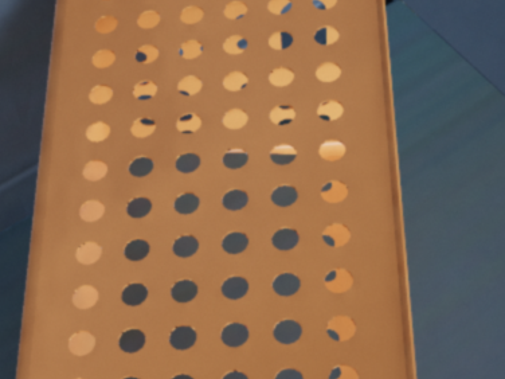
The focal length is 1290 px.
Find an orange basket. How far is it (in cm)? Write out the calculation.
Pixel: (365, 203)
Edges: (37, 175), (399, 175)
Apparent size = 399 - 37 = 362 px
True size ~ 11.5 cm
Depth = focal length * true size / apparent size = 1290 * 11.5 / 362 = 41.0 cm
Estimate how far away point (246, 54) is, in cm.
42.8
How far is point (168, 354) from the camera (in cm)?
37.1
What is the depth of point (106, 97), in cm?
55.3
